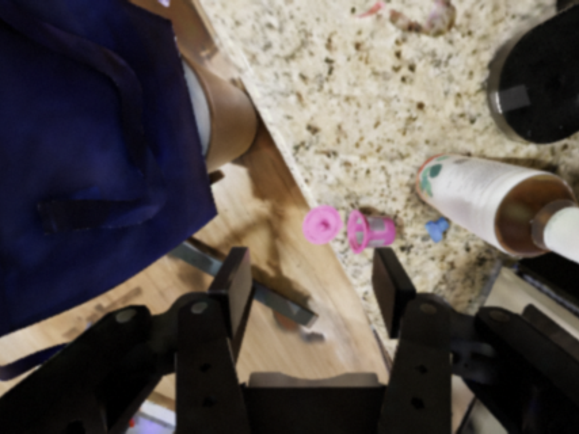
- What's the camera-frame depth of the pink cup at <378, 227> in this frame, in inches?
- Its depth is about 13.3 in.
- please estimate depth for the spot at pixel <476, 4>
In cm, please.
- I'd say 30.0 cm.
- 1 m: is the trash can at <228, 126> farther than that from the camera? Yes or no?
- No.
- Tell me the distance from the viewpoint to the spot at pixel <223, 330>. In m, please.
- Close to 0.085 m.
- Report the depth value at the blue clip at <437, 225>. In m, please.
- Somewhere near 0.361 m.
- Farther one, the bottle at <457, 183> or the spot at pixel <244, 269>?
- Looks like the bottle at <457, 183>.
